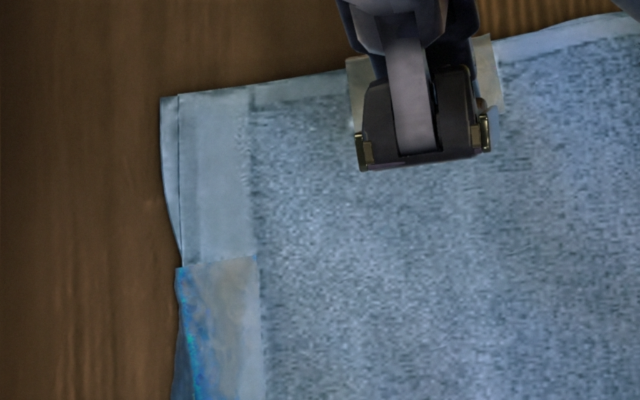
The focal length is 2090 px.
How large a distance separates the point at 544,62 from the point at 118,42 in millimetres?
140

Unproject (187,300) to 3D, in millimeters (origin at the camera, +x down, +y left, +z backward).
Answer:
(31, 41, -650)

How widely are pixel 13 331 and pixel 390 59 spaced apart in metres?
0.203

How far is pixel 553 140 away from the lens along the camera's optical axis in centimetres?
64.5

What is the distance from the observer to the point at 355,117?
657 mm

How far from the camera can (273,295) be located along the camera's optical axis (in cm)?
64.5

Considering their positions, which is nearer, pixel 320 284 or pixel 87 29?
pixel 320 284

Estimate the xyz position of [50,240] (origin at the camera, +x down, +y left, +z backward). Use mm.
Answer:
(13, 86, -669)

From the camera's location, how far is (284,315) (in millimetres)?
643

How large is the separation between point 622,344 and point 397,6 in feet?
0.550

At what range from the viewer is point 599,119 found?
25.34 inches

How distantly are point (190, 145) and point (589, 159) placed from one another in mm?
125

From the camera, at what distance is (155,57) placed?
682 millimetres

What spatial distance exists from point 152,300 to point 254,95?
72 mm

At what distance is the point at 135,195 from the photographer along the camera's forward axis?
2.196ft

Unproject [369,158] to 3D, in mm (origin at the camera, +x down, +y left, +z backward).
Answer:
(-10, -12, -513)

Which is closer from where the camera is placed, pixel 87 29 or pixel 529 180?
pixel 529 180

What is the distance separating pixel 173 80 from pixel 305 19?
1.86 inches

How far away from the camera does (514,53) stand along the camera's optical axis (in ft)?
2.150

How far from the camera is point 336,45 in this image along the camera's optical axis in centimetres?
67.3
